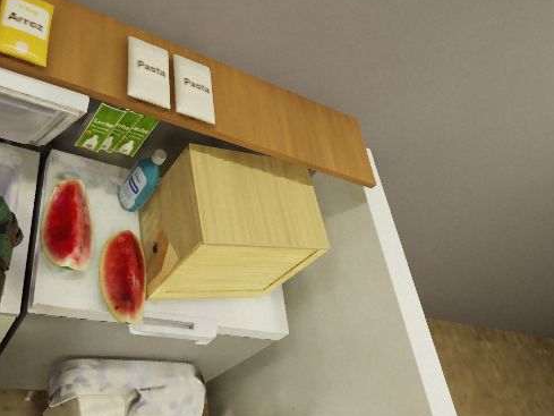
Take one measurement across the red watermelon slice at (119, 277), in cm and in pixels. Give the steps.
Actual size ≈ 13.2 cm
Edges: (98, 277), (145, 277)
Size in the image = 145 - 98 = 47 px
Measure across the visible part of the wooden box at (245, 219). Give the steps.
Actual size ≈ 54.5 cm
Edges: (139, 222), (321, 217)
Size in the image = sqrt((321 - 139)^2 + (222 - 217)^2) = 182 px
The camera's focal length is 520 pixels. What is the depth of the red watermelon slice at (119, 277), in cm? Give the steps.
Distance from the camera = focal length * actual size / size in the image = 520 * 13.2 / 47 = 146.0 cm
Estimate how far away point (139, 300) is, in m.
1.405
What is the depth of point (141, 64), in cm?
121.0
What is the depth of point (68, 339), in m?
1.537
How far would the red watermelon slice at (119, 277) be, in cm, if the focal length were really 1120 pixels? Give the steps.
Distance from the camera = focal length * actual size / size in the image = 1120 * 13.2 / 47 = 314.6 cm
